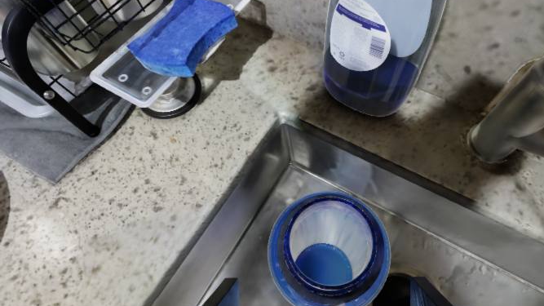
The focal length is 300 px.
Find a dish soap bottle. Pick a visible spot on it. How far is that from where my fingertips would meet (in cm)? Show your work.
Where the fingertips would meet: at (323, 285), depth ≈ 16.3 cm
Dish soap bottle: at (392, 32), depth ≈ 26.2 cm
Ahead = object depth - fingertip depth = 26.2 - 16.3 = 9.9 cm
Right of the fingertips ≈ 6.5 cm
Down from the fingertips ≈ -18.2 cm
Total distance = √(ahead² + right² + down²) = √(9.9² + 6.5² + (-18.2)²) = 21.7 cm
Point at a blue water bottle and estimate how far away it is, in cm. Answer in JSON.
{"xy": [336, 255], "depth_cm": 45.1}
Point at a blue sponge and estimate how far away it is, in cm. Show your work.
Pixel: (212, 19)
Edge pixels: (150, 70), (220, 2)
Span in the image = √((220 - 150)² + (70 - 2)²) = 98 px
Physical span ≈ 11.1 cm
Depth = focal length · physical span / span in the image = 300 · 11.1 / 98 = 34.0 cm
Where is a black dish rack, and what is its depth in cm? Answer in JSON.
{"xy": [116, 63], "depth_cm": 32.2}
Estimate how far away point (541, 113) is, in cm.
26.7
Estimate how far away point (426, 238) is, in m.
0.465
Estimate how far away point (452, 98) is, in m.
0.381
